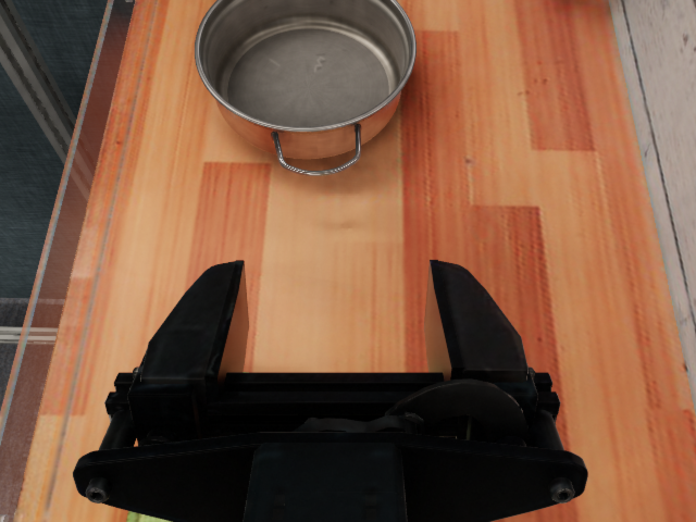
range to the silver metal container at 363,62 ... 13 in
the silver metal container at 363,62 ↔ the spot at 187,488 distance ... 10 in
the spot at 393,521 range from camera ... 4 in
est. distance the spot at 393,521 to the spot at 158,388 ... 2 in
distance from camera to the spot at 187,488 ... 5 in
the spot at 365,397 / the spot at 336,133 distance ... 7 in
